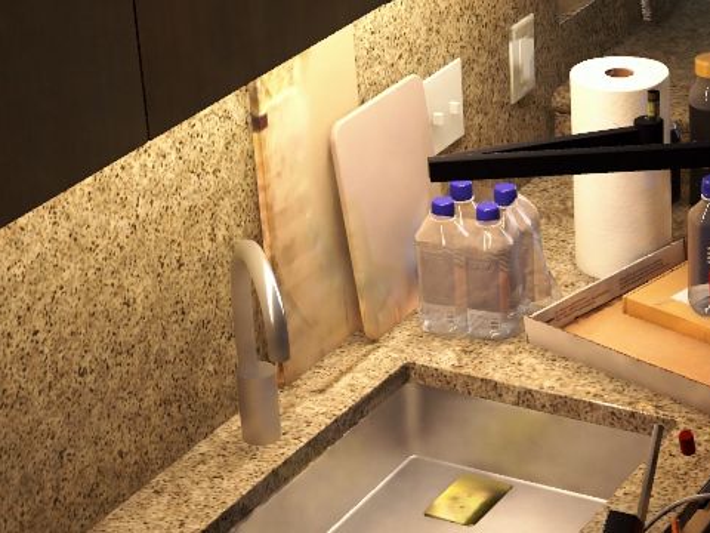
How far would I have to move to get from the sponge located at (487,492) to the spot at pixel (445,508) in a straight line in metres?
0.06

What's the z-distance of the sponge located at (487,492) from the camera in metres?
2.77

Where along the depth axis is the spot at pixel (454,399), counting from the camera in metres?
2.80

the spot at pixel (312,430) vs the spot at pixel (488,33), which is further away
spot at pixel (488,33)

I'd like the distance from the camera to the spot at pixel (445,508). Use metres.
2.74

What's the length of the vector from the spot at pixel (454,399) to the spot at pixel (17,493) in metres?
0.67

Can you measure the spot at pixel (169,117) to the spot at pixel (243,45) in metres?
0.13

